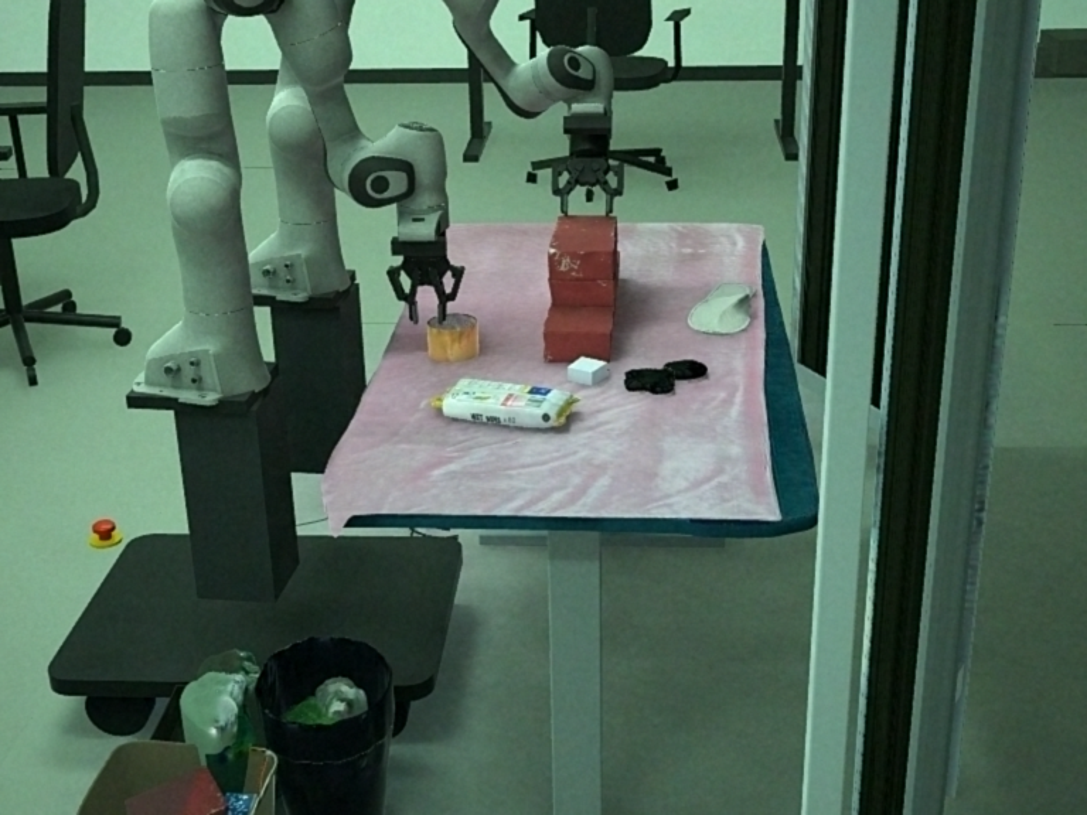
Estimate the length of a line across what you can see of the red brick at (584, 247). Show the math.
True span ≈ 12.0 cm
Opposite edges: (549, 247), (616, 247)
Span in pixels = 616 - 549 = 67 px
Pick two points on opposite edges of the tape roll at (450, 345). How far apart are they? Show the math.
True span ≈ 8.8 cm
Opposite edges: (427, 337), (478, 337)
Span in pixels = 478 - 427 = 51 px
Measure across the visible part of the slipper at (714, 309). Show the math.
True span ≈ 10.9 cm
Opposite edges: (692, 309), (751, 309)
Span in pixels = 751 - 692 = 59 px
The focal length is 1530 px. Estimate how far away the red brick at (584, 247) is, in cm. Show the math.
Distance = focal length * true span / span in pixels = 1530 * 12.0 / 67 = 274.0 cm
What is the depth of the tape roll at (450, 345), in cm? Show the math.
Distance = focal length * true span / span in pixels = 1530 * 8.8 / 51 = 264.0 cm
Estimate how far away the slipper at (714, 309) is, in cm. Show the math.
Distance = focal length * true span / span in pixels = 1530 * 10.9 / 59 = 282.7 cm
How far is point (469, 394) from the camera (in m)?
2.418
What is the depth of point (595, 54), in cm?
294.5
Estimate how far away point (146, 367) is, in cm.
250.4
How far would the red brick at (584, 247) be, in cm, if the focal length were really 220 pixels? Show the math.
Distance = focal length * true span / span in pixels = 220 * 12.0 / 67 = 39.4 cm
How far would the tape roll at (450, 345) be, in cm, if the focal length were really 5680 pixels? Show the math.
Distance = focal length * true span / span in pixels = 5680 * 8.8 / 51 = 980.1 cm
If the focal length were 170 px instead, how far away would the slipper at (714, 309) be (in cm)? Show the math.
Distance = focal length * true span / span in pixels = 170 * 10.9 / 59 = 31.4 cm
